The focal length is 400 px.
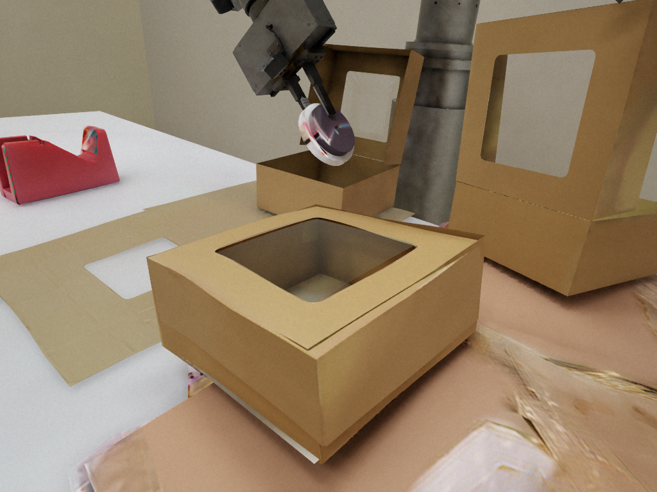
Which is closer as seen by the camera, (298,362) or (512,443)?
(298,362)

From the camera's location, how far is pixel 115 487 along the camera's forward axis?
19.7 centimetres

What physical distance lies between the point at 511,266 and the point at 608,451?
0.198m

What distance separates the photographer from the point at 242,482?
8.06 inches

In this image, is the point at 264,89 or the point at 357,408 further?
the point at 264,89

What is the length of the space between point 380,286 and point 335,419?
7.2cm

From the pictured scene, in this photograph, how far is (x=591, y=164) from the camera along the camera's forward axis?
320 millimetres

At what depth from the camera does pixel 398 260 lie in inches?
9.79

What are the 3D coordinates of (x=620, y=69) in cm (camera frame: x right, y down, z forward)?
(21.1, -12.8, 29.0)

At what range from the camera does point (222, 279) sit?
0.228 m

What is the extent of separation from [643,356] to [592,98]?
0.204 meters

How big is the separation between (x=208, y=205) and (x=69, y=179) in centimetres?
23.0

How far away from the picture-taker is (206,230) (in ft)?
1.782

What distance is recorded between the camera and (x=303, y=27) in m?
0.506

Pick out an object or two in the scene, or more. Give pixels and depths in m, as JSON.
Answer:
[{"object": "tape roll", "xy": [332, 149], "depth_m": 0.535}, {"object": "closed brown window box", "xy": [271, 328], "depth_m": 0.185}, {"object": "red tape dispenser", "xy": [24, 159], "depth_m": 0.580}]

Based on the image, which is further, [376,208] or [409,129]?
[409,129]

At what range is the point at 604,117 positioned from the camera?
0.305 m

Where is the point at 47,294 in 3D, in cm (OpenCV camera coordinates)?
(-27.5, 4.7, 39.3)
